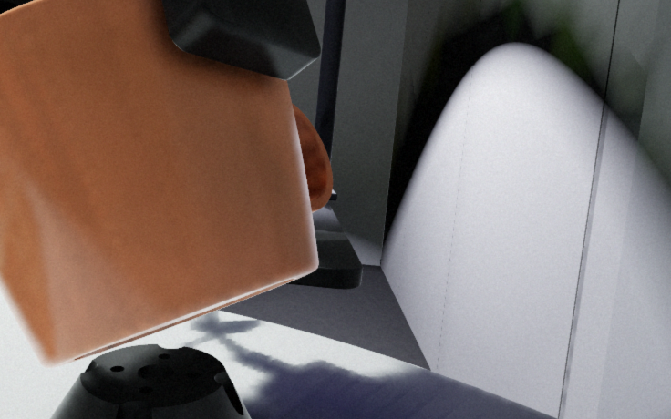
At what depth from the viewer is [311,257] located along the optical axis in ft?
0.282

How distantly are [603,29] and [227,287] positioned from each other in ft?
5.319

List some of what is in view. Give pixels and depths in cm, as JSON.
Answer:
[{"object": "orange cup", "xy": [180, 205], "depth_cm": 7.0}]

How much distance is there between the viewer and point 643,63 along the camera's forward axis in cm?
128.5

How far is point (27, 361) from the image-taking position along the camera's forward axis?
0.240 metres

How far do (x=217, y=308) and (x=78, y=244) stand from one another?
1.74 inches

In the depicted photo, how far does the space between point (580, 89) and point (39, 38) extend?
1682 mm

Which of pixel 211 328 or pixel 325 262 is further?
pixel 325 262

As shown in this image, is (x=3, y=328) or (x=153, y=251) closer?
(x=153, y=251)

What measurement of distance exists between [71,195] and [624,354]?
139.8 centimetres

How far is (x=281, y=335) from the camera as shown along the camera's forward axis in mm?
301

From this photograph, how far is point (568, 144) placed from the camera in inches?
63.64

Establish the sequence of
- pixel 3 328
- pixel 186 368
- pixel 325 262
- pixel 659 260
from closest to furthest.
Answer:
pixel 186 368
pixel 3 328
pixel 325 262
pixel 659 260

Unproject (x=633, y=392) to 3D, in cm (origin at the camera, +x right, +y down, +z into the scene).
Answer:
(60.0, 36.9, 121.8)

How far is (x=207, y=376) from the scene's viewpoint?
19.0 cm

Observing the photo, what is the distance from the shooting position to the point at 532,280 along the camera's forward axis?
1790 mm

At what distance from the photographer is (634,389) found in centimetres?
121.2

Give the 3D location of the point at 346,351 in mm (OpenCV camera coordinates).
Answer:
(5, 71, 291)
